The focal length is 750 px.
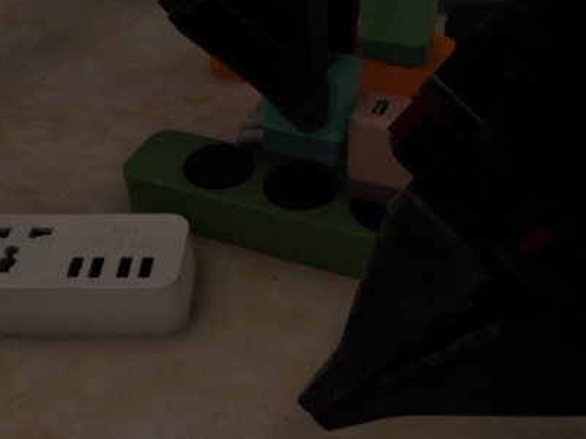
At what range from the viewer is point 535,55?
0.120 metres

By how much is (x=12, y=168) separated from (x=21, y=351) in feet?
0.478

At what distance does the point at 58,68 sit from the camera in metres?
0.525

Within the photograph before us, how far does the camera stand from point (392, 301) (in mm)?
145

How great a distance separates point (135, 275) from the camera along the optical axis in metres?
0.318

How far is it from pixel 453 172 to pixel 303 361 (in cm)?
21.1

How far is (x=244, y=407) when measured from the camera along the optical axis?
0.304 meters

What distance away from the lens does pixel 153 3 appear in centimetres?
60.4

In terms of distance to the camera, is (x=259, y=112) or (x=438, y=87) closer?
(x=438, y=87)

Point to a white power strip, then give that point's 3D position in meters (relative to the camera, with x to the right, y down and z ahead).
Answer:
(127, 262), at (-0.074, 0.019, 0.329)

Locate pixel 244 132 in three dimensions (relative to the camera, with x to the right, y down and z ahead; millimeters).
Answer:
(-25, -45, 385)

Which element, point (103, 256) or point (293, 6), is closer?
point (293, 6)

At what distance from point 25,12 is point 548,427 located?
504 mm

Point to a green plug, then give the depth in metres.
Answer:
(409, 3), 0.424 metres

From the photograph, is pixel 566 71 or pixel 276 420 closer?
pixel 566 71

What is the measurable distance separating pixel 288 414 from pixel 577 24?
0.687 feet

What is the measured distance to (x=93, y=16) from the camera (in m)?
0.588

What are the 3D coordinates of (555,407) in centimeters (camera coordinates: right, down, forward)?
(4.7, 3.4, 13.6)

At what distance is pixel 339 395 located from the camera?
0.563ft
